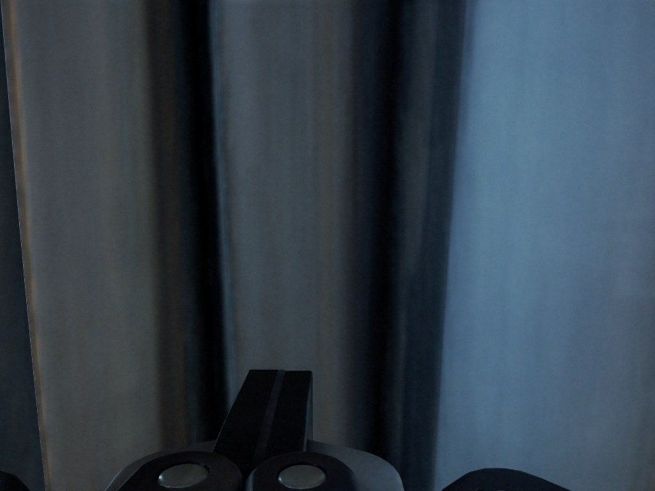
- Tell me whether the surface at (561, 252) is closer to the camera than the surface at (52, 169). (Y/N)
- N
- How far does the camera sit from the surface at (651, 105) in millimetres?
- 166 mm
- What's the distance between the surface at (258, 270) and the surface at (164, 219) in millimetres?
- 38 mm
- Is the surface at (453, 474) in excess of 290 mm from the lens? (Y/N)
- N
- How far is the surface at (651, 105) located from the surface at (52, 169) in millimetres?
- 182 mm
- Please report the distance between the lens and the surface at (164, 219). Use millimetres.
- 174 mm
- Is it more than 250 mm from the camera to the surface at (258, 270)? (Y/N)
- N
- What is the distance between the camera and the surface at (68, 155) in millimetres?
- 142 mm
